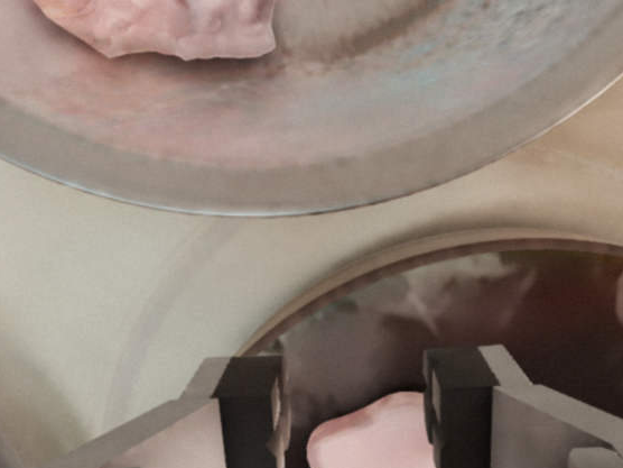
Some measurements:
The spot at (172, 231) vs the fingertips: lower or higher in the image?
higher
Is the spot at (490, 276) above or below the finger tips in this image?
above
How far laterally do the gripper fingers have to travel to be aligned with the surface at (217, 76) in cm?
left: 5.2 centimetres
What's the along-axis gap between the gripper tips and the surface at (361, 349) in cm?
7.4 centimetres
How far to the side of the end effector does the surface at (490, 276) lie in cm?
right: 4.9 centimetres
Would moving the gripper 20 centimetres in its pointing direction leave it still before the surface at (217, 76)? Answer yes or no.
no
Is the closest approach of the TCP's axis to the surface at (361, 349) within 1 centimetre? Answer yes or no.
no
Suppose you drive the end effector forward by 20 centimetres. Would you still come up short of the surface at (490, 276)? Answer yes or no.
no
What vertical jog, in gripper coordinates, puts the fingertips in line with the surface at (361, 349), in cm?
down: 2.9 centimetres
